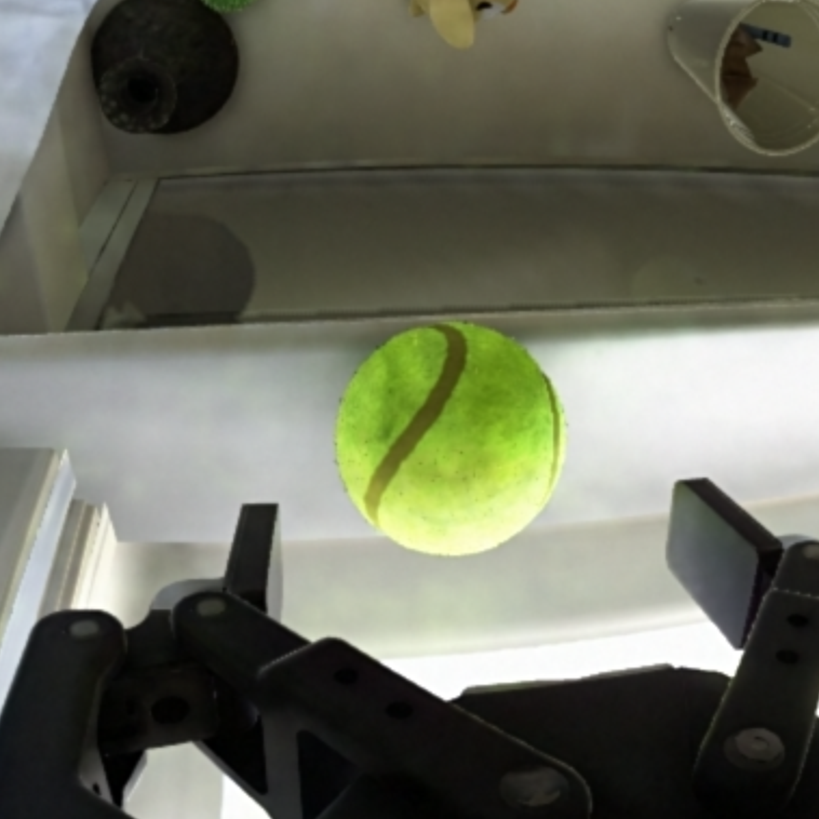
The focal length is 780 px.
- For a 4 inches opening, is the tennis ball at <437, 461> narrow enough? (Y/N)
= Y.
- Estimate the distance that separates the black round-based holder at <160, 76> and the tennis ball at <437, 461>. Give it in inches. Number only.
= 10.9
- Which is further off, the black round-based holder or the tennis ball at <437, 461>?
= black round-based holder
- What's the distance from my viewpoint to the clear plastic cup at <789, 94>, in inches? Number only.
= 15.7
